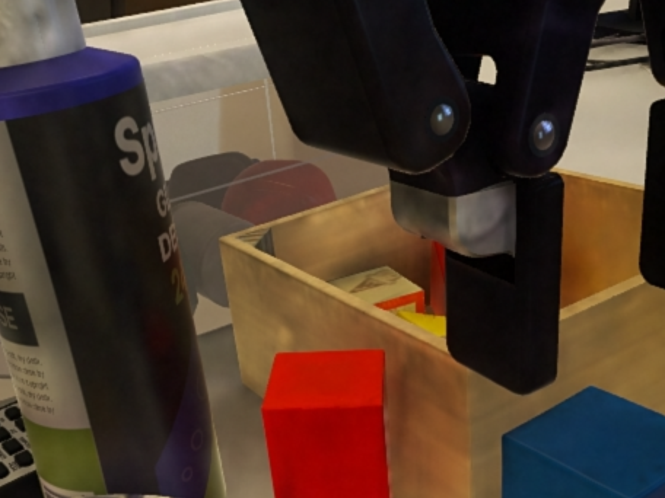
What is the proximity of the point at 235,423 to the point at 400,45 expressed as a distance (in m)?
0.219

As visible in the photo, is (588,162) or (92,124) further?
(588,162)

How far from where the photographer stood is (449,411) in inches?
8.42

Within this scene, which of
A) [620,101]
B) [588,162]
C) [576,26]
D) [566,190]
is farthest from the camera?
[620,101]

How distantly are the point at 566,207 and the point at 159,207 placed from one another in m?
0.188

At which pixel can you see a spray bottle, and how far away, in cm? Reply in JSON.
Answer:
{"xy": [89, 382], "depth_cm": 19.7}

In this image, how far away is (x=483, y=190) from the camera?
0.126 m

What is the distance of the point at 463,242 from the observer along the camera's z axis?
127 millimetres

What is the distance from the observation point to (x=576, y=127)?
24.86 inches

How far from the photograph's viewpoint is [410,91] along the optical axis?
0.352 ft

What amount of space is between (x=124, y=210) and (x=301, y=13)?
3.77 inches

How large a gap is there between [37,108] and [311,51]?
0.286 feet

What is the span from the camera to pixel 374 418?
0.637 ft

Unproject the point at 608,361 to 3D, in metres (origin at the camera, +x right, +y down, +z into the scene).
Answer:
(0.075, 0.031, 0.235)

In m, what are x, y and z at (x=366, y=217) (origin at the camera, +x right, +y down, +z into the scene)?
(0.013, -0.012, 0.337)

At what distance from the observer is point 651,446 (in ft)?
0.554

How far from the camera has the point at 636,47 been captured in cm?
89.0

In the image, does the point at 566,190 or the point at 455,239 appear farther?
the point at 566,190
